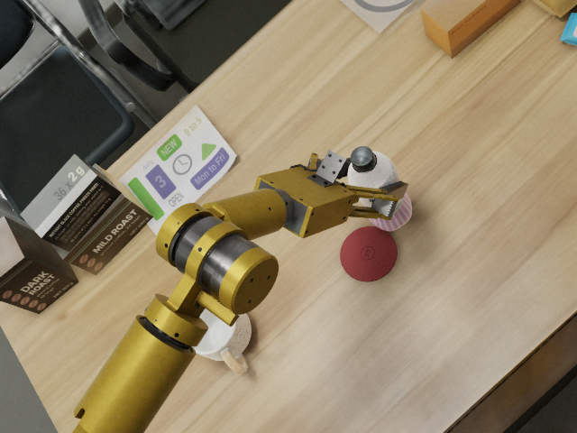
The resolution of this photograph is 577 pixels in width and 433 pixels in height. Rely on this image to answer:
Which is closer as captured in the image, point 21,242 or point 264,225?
point 264,225

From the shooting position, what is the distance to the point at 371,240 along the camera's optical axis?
3.538ft

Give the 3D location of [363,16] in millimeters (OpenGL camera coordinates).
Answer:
(137, 364, -1235)

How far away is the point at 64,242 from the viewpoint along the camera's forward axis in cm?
111.7

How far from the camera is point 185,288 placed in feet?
2.015

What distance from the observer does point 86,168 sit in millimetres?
1096

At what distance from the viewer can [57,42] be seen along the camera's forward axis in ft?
6.815

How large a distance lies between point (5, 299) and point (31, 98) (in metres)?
1.034

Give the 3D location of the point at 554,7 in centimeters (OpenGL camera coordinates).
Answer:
(42.9, 33.7, -109.5)

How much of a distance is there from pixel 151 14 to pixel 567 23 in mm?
1097

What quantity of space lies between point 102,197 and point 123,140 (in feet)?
2.616

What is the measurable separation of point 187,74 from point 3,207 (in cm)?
65.6

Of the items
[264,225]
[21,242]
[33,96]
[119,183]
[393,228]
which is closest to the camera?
[264,225]

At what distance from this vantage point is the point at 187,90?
1762mm

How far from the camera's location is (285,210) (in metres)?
0.738

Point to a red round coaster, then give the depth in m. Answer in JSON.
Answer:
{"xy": [363, 251], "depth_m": 1.076}

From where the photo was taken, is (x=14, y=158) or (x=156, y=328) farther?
(x=14, y=158)

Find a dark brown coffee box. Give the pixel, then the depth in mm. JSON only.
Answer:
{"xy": [118, 214], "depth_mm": 1160}

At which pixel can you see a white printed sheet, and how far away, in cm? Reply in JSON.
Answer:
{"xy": [171, 181], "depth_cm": 124.3}

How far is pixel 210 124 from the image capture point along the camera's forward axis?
1249 mm
